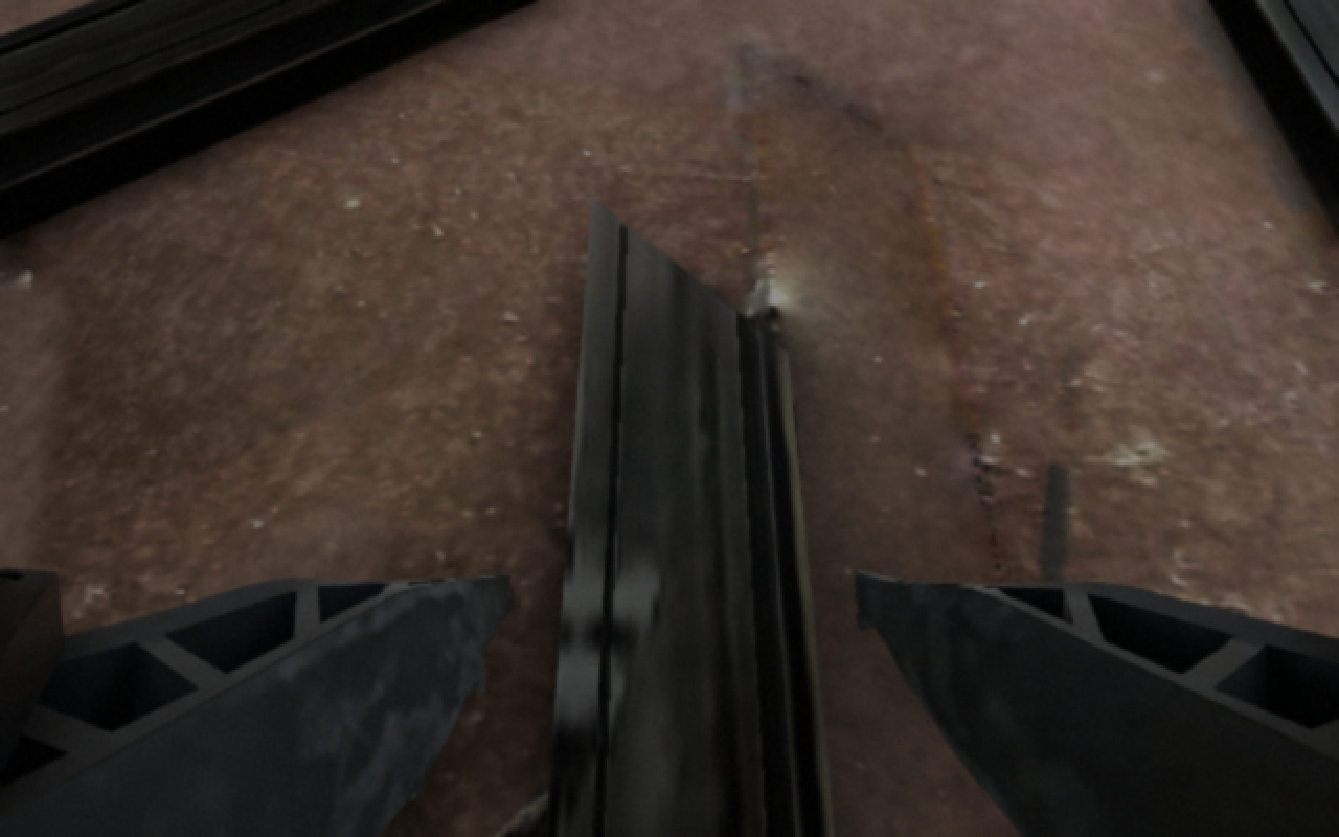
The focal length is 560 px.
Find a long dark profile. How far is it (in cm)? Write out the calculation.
Position in the image: (716, 595)
Endpoints: (569, 516), (802, 516)
Apparent span = 802 − 569 = 233 px
Actual span ≈ 4.4 cm
Distance from the camera = focal length × actual span ÷ apparent span = 560 × 4.4 ÷ 233 = 10.6 cm
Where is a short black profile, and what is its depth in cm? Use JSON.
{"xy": [137, 164], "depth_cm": 17.3}
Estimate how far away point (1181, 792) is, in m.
0.040
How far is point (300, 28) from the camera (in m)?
0.173
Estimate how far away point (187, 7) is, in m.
0.167
